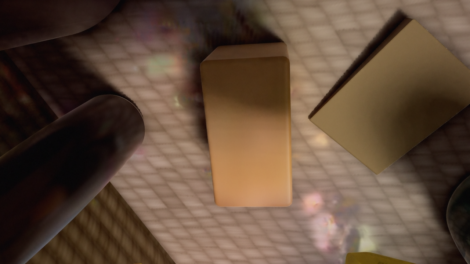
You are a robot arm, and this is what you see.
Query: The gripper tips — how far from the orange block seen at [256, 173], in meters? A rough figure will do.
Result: Approx. 0.06 meters.
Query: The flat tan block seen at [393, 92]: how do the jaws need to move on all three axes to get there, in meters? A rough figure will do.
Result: Right: 0.07 meters, up: 0.02 meters, forward: 0.09 meters.
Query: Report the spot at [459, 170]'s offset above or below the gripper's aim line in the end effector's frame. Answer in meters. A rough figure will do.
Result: Down: 0.02 meters.
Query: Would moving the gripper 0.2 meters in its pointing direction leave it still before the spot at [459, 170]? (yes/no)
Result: No.
